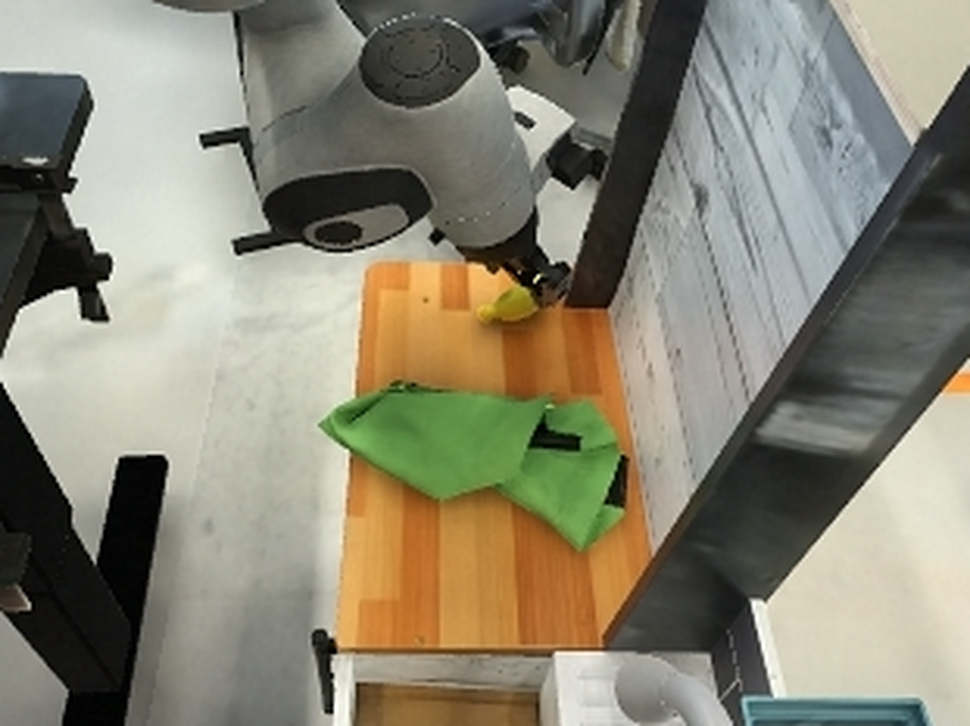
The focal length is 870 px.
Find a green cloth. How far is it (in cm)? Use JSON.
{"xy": [403, 437], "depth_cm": 73.1}
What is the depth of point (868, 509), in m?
1.392
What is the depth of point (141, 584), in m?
1.140
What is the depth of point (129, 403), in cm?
144.1
